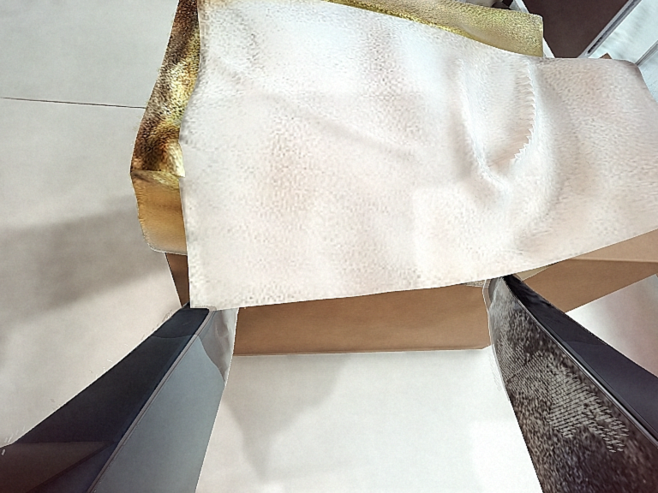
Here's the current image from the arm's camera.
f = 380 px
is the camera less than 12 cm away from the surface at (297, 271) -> Yes
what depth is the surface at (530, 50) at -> 14.0 cm
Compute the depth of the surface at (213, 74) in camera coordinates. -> 9.7 cm
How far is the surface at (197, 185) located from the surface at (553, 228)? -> 8.9 cm
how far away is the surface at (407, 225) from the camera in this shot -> 9.5 cm
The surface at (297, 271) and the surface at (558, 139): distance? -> 8.0 cm
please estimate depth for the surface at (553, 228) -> 9.8 cm
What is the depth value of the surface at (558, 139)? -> 10.4 cm
